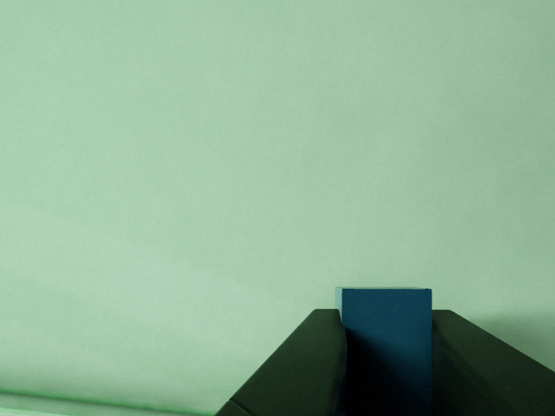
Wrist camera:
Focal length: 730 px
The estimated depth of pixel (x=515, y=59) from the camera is 16 cm.
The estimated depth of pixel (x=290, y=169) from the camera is 16 cm.
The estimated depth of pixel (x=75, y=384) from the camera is 15 cm.
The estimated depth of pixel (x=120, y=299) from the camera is 15 cm.
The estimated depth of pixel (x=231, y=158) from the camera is 16 cm.
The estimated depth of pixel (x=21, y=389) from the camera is 15 cm.
